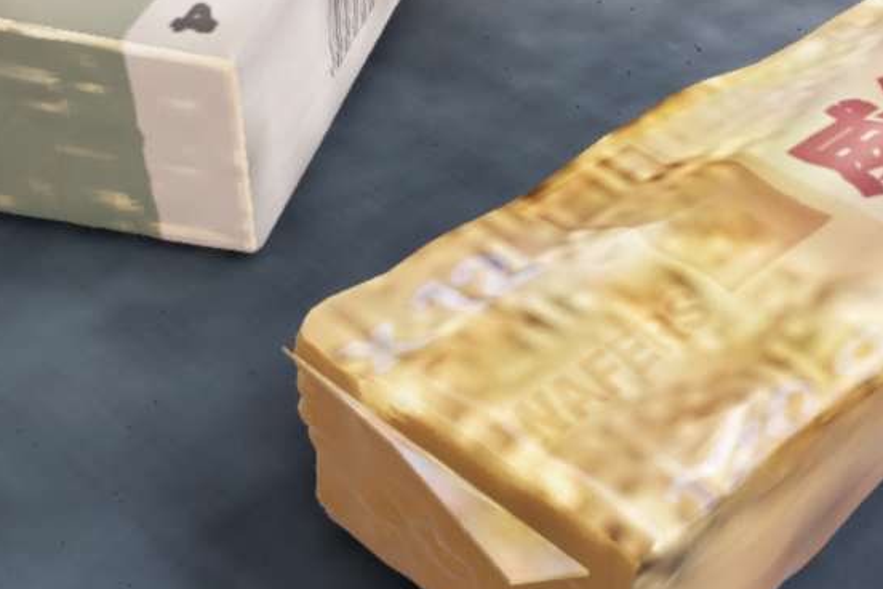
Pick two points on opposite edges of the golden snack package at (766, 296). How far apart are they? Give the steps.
Physical size ≈ 7.1 cm
Edges: (654, 107), (877, 484)
Size in the image = sqrt((877 - 654)^2 + (484 - 107)^2) = 438 px
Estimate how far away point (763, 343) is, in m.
0.151
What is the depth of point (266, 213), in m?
0.219
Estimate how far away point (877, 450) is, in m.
0.172
